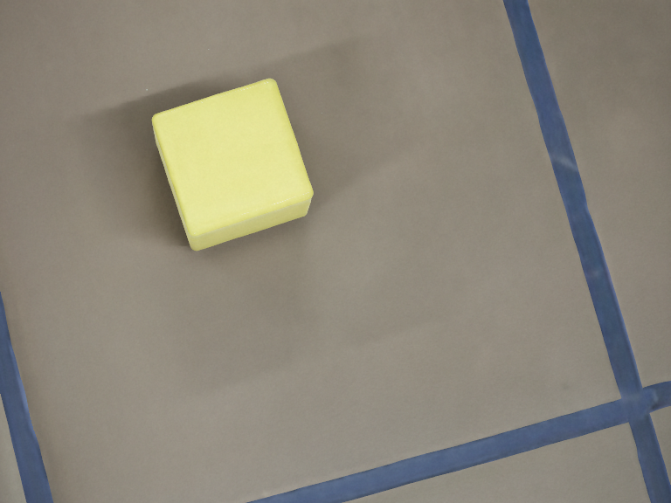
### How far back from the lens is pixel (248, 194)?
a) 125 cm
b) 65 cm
b

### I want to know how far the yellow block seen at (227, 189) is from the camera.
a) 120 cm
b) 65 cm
b

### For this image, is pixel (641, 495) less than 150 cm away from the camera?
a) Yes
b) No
a

